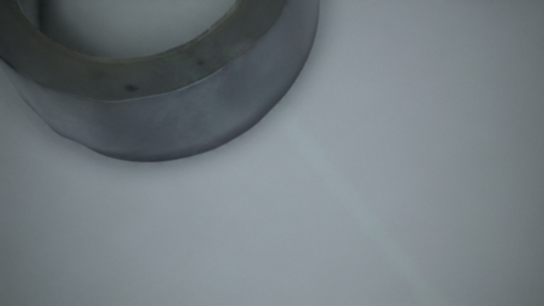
Q: What's the depth to the grey tape roll at (210, 77), in inches? Round it.
A: Around 16 inches
Q: What depth does the camera see the point at (320, 106) at, in inches? Round it.
A: Around 18 inches
Q: what depth is the point at (44, 138) at
Use inches. Round it.
A: Around 18 inches
Q: Compute the norm of the vector from the grey tape roll at (210, 77) to the point at (456, 224). Use inches. Round it.
A: Around 3 inches
Q: 30 inches: is the point at (24, 140) farther than that from the camera? Return a boolean.
A: False
Q: How far away from the viewer does the point at (399, 279) sit, in inches? Round it.
A: Around 17 inches
